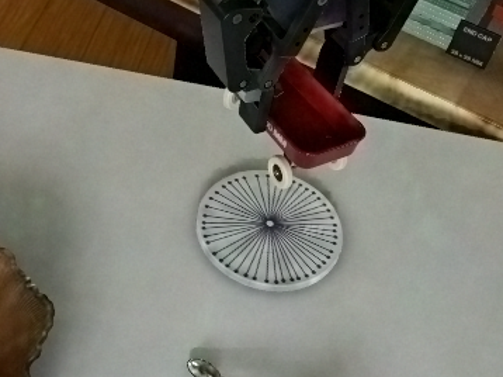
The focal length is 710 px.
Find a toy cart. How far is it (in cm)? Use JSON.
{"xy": [302, 103], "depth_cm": 46.1}
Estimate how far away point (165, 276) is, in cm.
46.9
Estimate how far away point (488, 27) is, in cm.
63.3
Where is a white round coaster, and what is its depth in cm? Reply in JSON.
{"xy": [249, 231], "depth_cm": 49.1}
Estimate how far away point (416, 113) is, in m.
0.640
